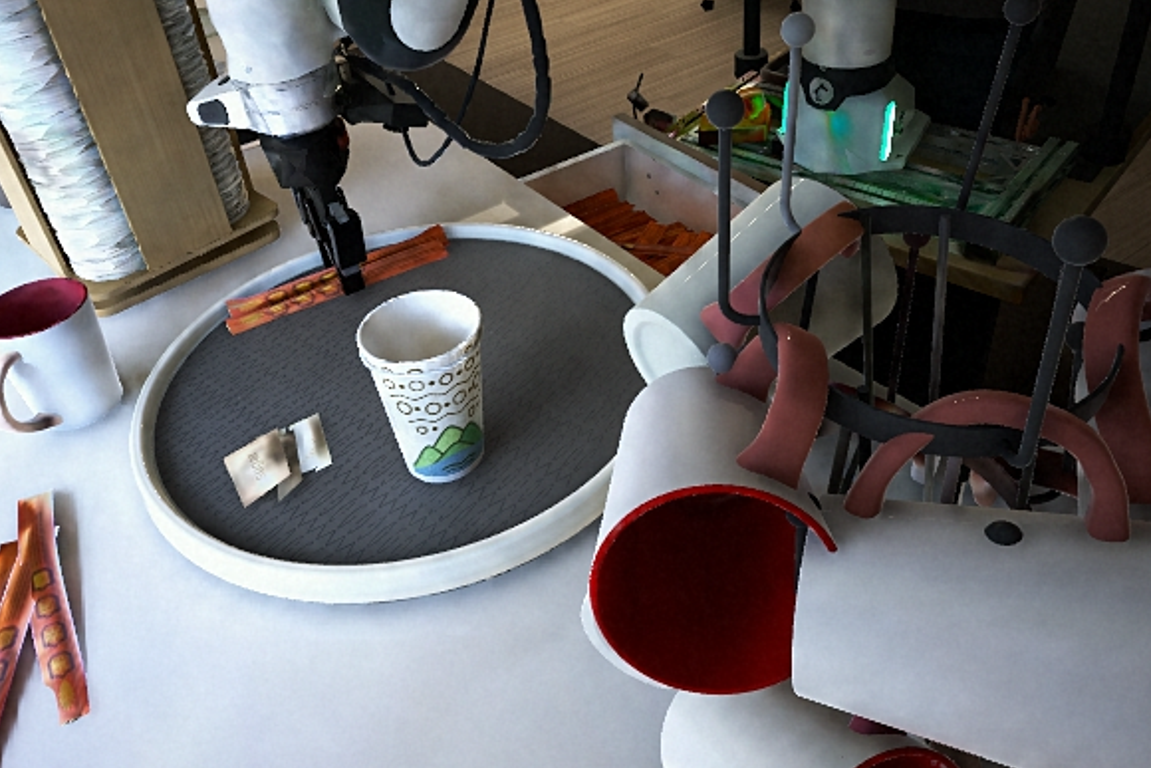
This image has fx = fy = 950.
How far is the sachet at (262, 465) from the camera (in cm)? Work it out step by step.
Actual span ≈ 4.1 cm
Edges: (234, 482), (283, 454)
Span in the image = √((283 − 234)² + (482 − 454)²) = 56 px
Distance from the camera = focal length × actual span ÷ span in the image = 950 × 4.1 ÷ 56 = 69.6 cm
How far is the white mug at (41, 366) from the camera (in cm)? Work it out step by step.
Actual span ≈ 13.0 cm
Edges: (14, 288), (64, 430)
Span in the image = √((64 − 14)² + (430 − 288)²) = 151 px
Distance from the camera = focal length × actual span ÷ span in the image = 950 × 13.0 ÷ 151 = 81.8 cm
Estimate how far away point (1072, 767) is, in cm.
28.4
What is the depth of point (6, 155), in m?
0.90
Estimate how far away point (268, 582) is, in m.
0.65
